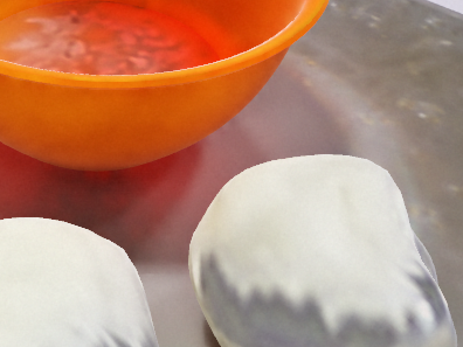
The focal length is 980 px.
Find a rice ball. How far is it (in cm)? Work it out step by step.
Pixel: (338, 270)
Edge pixels: (189, 269), (434, 269)
Apparent span = 434 - 189 = 245 px
True span ≈ 6.7 cm
Depth = focal length · true span / apparent span = 980 · 6.7 / 245 = 26.8 cm
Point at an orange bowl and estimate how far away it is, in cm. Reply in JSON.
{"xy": [57, 18], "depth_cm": 40.9}
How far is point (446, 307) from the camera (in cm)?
25.5
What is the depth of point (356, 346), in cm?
24.8
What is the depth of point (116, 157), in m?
0.324
